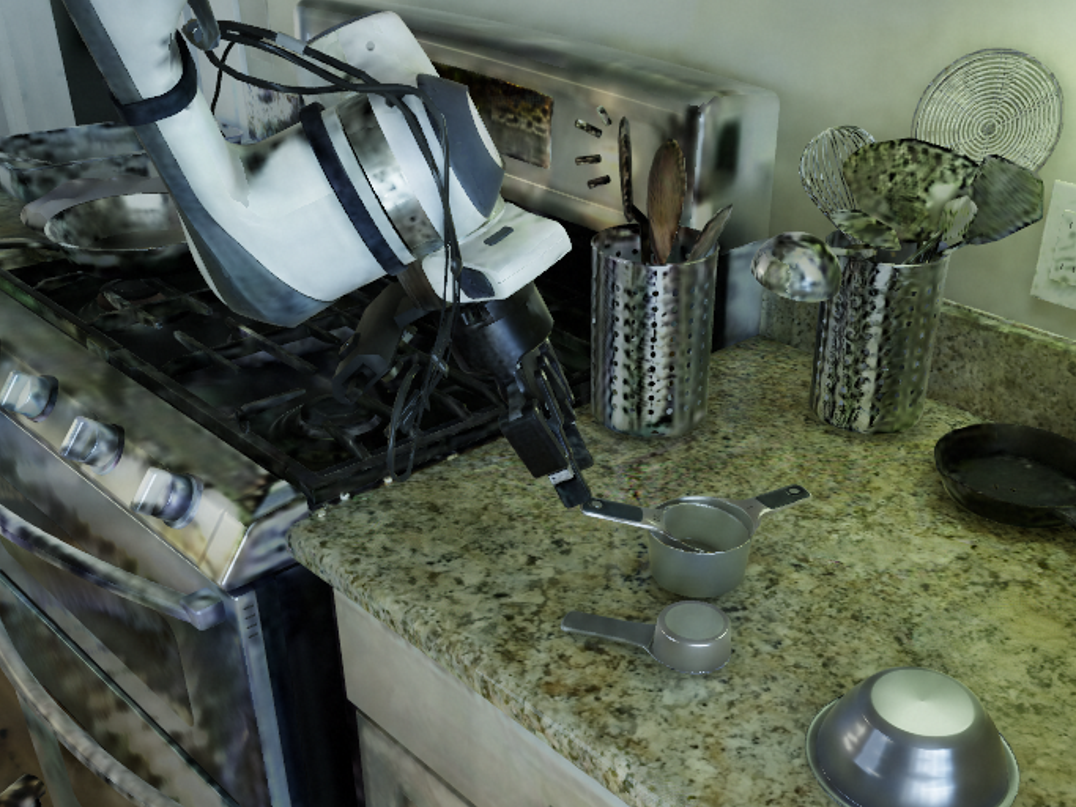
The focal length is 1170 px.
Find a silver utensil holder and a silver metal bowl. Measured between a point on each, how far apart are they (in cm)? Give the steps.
Silver utensil holder: pixel (624, 409), depth ≈ 113.3 cm
Silver metal bowl: pixel (909, 784), depth ≈ 71.5 cm
Offset across the image ≈ 32.6 cm
Depth offset = 113.3 - 71.5 = 41.8 cm
Distance = √(offset across the image² + depth offset²) = √(32.6² + 41.8²) = 53.0 cm
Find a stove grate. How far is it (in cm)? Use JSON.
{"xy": [222, 424], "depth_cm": 108.8}
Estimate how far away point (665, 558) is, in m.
0.91
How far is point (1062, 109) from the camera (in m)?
1.05
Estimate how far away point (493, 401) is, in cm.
115.6
